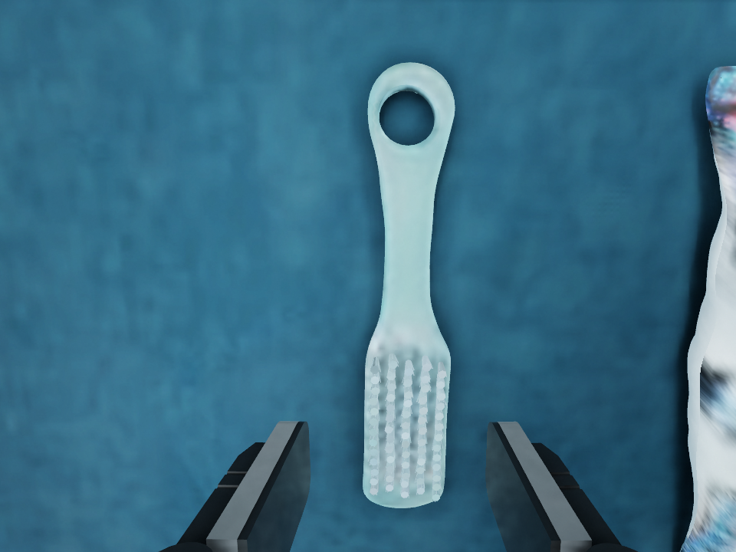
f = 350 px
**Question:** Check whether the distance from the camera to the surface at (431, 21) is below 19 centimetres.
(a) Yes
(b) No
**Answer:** (a) Yes

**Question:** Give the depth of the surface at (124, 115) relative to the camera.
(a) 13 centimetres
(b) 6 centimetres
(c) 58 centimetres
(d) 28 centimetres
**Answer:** (a) 13 centimetres

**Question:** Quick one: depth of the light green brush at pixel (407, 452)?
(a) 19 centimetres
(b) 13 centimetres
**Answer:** (b) 13 centimetres

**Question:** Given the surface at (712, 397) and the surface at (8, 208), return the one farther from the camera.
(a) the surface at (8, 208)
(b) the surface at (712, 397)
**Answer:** (a) the surface at (8, 208)

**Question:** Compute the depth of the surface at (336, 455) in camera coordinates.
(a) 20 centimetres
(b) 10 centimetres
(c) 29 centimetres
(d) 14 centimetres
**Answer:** (d) 14 centimetres

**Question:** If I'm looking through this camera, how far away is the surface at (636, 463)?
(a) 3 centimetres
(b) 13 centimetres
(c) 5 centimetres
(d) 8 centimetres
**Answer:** (b) 13 centimetres

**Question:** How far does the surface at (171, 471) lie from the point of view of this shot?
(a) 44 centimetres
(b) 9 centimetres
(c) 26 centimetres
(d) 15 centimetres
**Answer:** (d) 15 centimetres

